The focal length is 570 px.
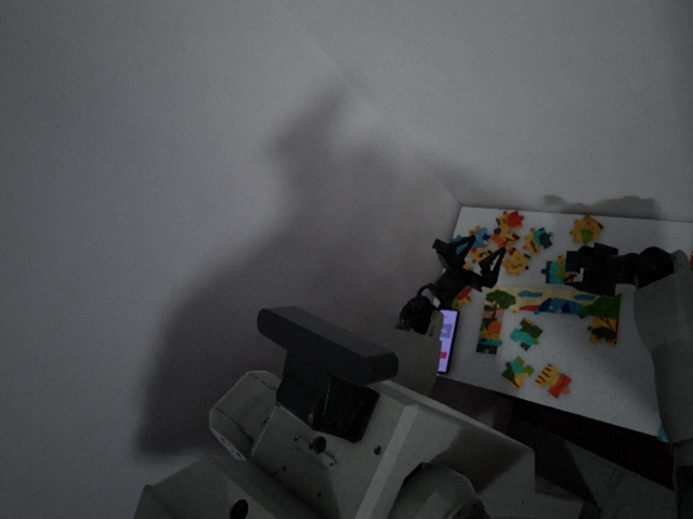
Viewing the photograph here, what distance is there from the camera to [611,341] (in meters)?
1.178

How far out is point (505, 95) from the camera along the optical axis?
99.6 centimetres

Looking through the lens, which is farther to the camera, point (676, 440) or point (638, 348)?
point (638, 348)

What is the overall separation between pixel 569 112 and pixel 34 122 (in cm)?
81.6

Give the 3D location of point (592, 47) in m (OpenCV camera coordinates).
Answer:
(0.356, -0.307, 0.812)

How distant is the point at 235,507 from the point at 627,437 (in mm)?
1471

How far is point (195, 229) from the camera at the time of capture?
896mm

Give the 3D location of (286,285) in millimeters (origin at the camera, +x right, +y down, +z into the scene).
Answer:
(-111, 49, 1062)

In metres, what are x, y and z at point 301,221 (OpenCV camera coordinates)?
(-0.084, -0.072, 1.072)

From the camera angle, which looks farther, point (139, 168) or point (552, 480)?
point (552, 480)

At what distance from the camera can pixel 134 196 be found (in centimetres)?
81.3

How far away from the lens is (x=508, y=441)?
820 mm

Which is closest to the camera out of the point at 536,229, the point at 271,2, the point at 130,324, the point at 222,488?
the point at 222,488

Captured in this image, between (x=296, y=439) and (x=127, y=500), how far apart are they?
14.19 inches

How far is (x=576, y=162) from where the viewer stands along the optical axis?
1.122 metres

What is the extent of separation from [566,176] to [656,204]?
193mm

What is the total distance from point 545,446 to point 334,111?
1.154 metres

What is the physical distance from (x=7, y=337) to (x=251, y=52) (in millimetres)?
554

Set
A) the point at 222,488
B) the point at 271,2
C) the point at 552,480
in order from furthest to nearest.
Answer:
the point at 552,480, the point at 271,2, the point at 222,488

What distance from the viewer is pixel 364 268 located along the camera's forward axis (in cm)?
123.7

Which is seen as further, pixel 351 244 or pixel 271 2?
pixel 351 244

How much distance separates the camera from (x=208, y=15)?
86.8cm

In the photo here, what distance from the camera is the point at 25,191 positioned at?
0.705m
